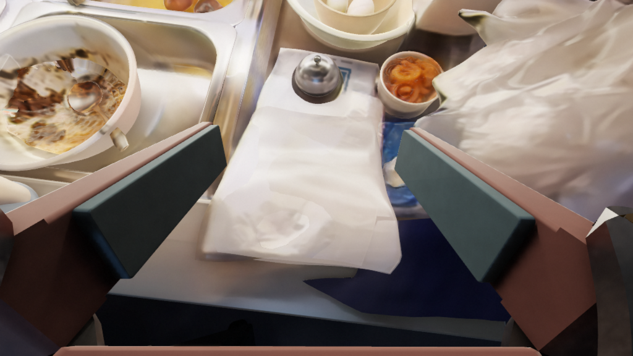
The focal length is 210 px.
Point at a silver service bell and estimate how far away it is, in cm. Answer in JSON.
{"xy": [318, 78], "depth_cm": 30.7}
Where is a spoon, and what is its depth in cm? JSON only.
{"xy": [93, 89], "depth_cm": 32.9}
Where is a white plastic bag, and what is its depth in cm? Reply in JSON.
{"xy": [353, 191], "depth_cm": 23.6}
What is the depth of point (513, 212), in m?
0.041
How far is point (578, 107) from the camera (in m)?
0.136
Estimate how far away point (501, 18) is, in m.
0.198
